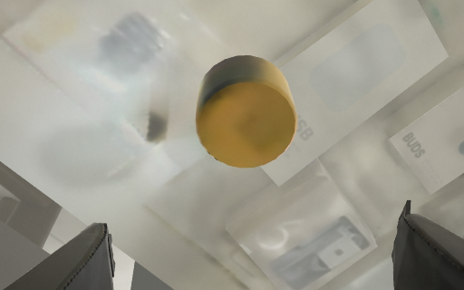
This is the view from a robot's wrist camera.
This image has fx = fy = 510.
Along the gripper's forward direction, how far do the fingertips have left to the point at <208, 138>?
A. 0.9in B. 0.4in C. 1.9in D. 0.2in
C

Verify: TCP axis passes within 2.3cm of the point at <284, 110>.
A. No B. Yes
B

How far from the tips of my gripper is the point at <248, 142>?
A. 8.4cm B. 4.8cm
B

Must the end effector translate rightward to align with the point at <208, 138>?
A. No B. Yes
A

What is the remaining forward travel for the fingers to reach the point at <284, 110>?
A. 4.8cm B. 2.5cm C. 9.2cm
A

